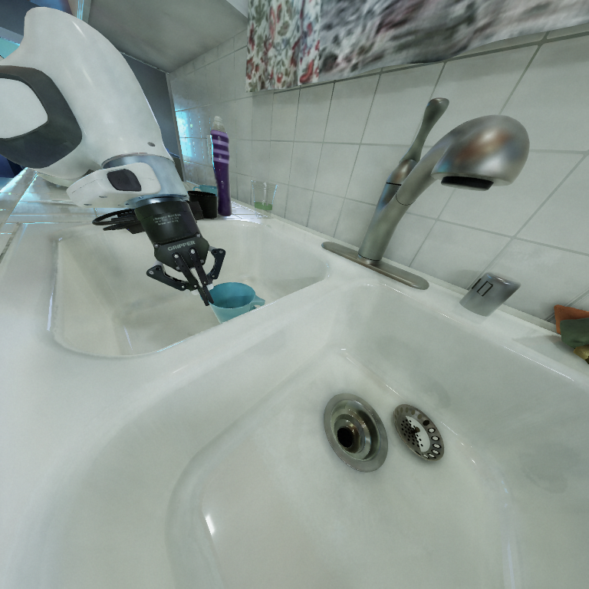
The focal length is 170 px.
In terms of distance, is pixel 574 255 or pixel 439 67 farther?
pixel 439 67

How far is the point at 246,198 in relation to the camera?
0.751 metres

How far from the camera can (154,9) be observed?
502mm

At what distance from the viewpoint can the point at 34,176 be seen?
582 mm

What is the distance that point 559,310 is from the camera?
0.862ft

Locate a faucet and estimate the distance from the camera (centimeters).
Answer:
(429, 114), 22.4 centimeters

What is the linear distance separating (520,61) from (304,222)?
443 mm

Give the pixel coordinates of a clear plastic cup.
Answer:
(264, 200)

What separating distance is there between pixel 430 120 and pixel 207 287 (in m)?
0.424

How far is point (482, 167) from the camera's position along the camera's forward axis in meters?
0.117

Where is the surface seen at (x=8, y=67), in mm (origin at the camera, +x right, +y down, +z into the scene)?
(-286, -227, 170)

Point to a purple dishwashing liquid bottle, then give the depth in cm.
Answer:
(220, 153), 46.7 cm

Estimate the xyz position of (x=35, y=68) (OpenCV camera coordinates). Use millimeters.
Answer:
(-273, -238, 179)

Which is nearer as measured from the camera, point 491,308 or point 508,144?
point 508,144

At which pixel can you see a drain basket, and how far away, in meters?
(427, 424), 0.325 meters

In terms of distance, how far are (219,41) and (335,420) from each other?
118.6cm

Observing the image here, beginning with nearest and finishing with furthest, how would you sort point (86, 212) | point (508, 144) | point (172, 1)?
1. point (508, 144)
2. point (86, 212)
3. point (172, 1)

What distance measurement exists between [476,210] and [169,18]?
1024 mm

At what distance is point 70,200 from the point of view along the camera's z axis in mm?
411

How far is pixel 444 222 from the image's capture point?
337 mm

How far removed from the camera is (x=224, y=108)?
67.5 centimetres
